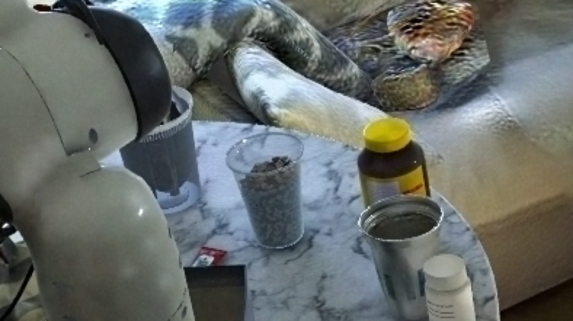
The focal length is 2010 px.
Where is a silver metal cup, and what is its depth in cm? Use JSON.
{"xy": [403, 231], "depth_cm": 235.3}
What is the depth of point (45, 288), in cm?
147.1
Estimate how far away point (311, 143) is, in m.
2.72
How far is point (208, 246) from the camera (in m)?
2.55
